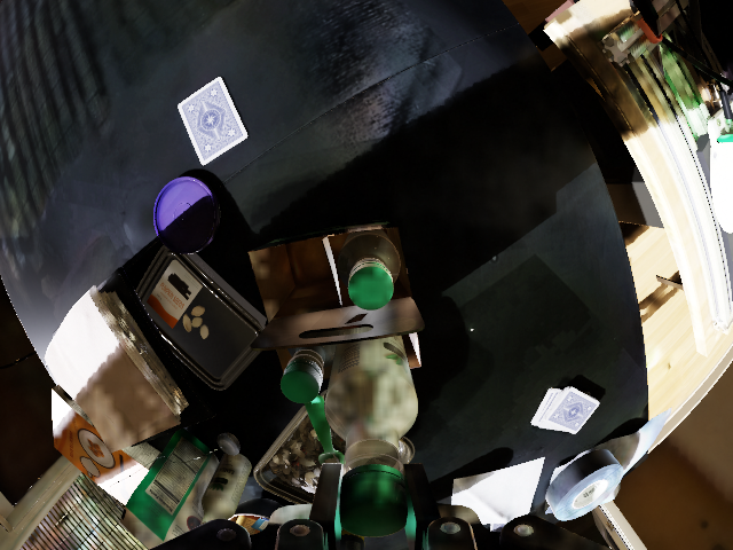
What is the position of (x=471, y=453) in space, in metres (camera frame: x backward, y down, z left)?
(-0.406, 0.261, -0.154)

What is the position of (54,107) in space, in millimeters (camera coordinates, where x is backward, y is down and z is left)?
(-281, -262, 486)

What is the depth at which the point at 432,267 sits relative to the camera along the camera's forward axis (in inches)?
13.51

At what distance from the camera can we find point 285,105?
30.3 cm

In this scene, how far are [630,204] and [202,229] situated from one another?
0.632 m

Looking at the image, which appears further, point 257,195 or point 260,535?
point 257,195

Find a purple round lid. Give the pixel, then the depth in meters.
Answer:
[190, 226], 0.323 meters

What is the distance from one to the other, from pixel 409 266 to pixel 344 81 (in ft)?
0.694

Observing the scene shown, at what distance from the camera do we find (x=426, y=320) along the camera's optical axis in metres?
0.357

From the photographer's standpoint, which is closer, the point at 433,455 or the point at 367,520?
the point at 367,520

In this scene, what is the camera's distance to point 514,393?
0.383 meters

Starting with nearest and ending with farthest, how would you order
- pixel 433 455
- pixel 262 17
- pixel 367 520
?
pixel 367 520, pixel 262 17, pixel 433 455

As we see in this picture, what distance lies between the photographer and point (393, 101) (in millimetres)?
303

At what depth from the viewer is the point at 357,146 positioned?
12.36 inches

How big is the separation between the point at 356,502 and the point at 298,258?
10.92 inches

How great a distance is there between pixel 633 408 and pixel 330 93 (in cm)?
68.4

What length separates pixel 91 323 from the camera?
0.259 metres

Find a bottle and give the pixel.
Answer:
(225, 492)

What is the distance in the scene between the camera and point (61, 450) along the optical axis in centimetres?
36.7
